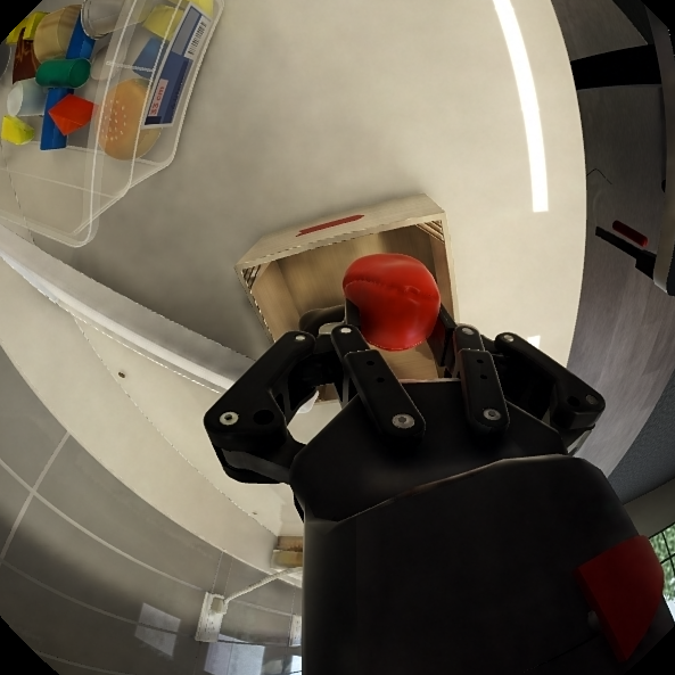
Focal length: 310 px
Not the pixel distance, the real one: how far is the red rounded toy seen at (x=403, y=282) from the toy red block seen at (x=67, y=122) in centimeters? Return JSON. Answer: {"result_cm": 29.6}
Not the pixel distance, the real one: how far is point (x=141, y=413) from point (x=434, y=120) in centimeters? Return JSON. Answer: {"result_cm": 51.9}
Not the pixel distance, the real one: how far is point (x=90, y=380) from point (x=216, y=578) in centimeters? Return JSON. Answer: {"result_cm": 46.0}
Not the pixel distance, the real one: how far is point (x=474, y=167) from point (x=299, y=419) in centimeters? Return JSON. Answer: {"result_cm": 32.3}
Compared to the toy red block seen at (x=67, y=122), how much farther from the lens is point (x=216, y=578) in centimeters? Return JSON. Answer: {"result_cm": 31.9}
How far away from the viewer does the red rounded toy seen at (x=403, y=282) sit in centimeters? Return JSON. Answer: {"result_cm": 12.9}
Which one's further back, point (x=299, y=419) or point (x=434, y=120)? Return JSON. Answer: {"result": "point (x=299, y=419)"}
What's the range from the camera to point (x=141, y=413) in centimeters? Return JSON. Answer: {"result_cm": 40.4}
